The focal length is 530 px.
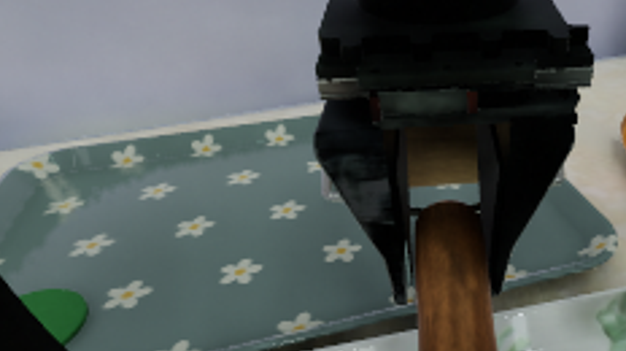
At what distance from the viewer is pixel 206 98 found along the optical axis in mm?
666

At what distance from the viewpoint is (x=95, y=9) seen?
609mm

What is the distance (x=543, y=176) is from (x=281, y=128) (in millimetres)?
432

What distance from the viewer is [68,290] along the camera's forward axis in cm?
40.0

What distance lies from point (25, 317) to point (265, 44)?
24.60 inches

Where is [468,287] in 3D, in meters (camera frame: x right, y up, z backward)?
(0.052, -0.037, -0.167)

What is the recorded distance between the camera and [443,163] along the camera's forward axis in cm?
23.1

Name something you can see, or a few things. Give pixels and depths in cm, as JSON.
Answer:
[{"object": "wooden dough roller", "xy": [457, 284], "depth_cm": 16.8}]

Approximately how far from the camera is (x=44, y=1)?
0.601 m

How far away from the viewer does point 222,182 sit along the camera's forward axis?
0.507 metres

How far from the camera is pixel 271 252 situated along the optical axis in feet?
1.326

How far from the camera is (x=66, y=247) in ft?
1.489

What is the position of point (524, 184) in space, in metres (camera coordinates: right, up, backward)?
(0.068, -0.003, -0.156)
